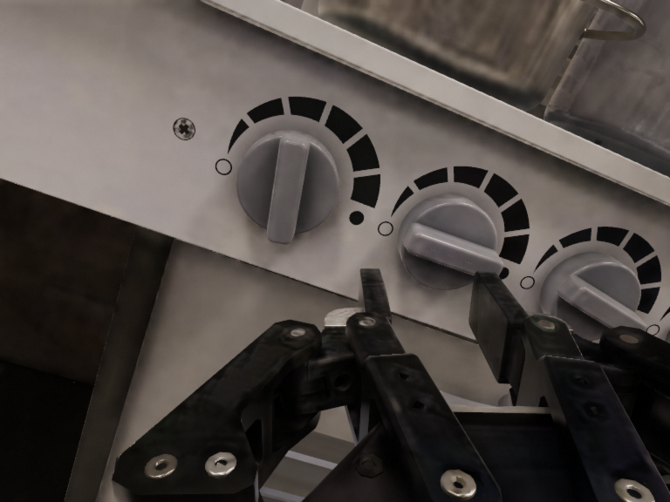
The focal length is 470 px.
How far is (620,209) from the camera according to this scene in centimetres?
20.0

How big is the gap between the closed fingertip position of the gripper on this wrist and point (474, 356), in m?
0.079

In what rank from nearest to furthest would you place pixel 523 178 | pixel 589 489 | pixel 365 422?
pixel 589 489 < pixel 365 422 < pixel 523 178

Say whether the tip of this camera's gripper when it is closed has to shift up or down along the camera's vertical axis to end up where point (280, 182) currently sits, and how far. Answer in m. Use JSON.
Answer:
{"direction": "up", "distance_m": 0.040}

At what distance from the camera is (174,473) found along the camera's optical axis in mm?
75

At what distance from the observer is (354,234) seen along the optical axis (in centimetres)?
19.9

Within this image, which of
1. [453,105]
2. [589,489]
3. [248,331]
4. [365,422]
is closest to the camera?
[589,489]

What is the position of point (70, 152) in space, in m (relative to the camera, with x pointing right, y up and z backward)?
(-0.103, 0.038, -0.181)

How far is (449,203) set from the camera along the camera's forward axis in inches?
7.16

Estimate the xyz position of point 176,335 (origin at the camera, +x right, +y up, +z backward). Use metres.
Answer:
(-0.075, -0.040, -0.221)

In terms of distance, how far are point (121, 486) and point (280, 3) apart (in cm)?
14.1

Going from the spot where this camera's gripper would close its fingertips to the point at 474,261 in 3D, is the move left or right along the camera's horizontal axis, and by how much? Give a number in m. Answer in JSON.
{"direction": "right", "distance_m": 0.021}

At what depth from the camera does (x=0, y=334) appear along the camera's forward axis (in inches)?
20.34

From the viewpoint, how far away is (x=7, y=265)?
1.593 ft

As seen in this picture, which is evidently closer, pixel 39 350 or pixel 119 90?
pixel 119 90

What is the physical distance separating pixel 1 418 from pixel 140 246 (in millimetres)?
406

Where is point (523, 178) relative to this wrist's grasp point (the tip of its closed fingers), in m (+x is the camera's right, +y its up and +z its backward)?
(0.045, 0.046, -0.023)

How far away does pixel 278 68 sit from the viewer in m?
0.172

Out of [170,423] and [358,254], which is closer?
[170,423]

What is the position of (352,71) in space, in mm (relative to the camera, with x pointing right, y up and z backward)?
(6, 67, -174)

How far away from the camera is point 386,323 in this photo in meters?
0.122

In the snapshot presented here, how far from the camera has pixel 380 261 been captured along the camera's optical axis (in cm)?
20.4

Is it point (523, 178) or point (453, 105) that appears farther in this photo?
point (523, 178)

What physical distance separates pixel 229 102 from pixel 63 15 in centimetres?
6.2

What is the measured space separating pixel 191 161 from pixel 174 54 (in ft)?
0.128

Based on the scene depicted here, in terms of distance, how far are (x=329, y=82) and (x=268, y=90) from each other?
2.3 cm

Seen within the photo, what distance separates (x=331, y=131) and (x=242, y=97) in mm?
36
